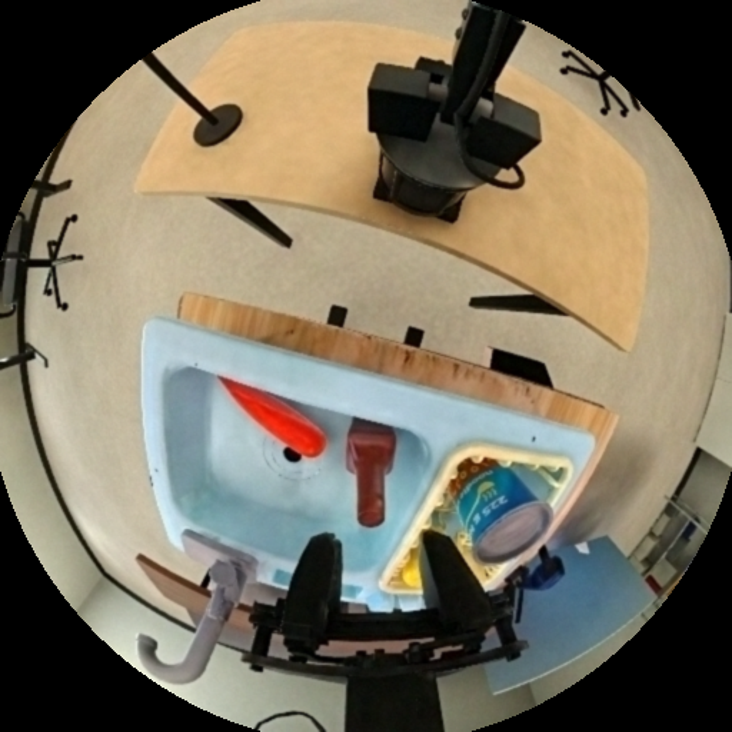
In this photo, does the gray faucet spout located at column 226, row 609 lie less than 2in from the point the shot was taken from? Answer: no
If you measured from the camera, would the blue clamp located at column 535, row 581 or the spot at column 226, row 409 be closer? Answer: the spot at column 226, row 409
please estimate depth for the spot at column 609, row 292 Answer: 9.6in
Need the closer of the spot at column 318, row 199 and the orange red carrot located at column 279, row 416 to the camera. Answer: the orange red carrot located at column 279, row 416
Camera-wise, the spot at column 634, row 255 or the yellow dish rack located at column 475, row 452, which is closer? Answer: the yellow dish rack located at column 475, row 452
The spot at column 536, row 581 is less than 8in from camera, true? Answer: no
Where along the depth axis is the spot at column 346, row 86, counting from the camera? Answer: 7.4in
the camera and the spot at column 356, row 439 more than 5in apart? Answer: yes
